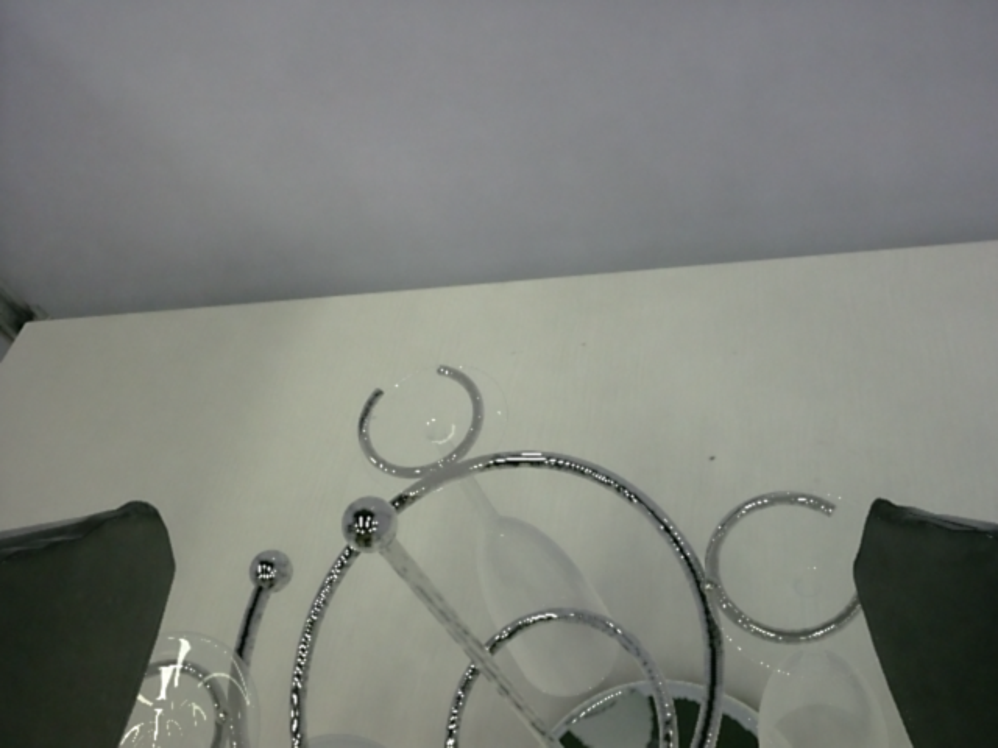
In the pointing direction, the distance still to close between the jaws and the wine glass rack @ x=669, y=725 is 9.2 centimetres.
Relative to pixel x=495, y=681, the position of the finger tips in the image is higher.
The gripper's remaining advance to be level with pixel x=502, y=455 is 15.8 centimetres.
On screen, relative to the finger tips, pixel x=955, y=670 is lower.
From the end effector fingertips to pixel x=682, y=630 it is 43.9 centimetres.
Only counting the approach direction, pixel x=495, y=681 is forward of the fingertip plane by 9.7 centimetres.
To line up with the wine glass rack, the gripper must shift right.
